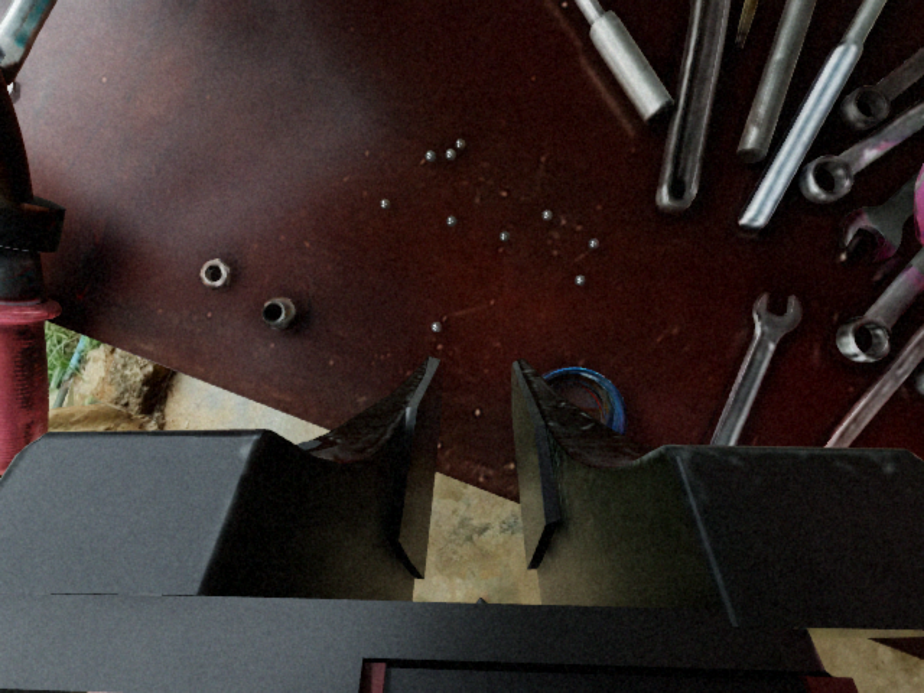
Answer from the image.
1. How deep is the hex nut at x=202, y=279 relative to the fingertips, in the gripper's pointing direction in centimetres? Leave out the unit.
5.3
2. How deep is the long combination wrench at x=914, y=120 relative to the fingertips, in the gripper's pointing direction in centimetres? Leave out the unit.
11.1
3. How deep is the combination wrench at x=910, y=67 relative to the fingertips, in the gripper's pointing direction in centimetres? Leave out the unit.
13.1
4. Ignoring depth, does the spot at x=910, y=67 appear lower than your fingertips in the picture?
no
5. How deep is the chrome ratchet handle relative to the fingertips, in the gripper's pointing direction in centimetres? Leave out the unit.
7.8
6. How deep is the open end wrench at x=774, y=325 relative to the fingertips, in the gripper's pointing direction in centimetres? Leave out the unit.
3.5
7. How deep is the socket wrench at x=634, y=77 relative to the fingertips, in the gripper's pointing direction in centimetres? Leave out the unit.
11.7
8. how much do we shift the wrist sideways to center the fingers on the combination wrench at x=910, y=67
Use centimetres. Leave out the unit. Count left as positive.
-19.0
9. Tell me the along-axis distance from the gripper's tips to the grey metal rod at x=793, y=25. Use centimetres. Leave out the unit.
14.0
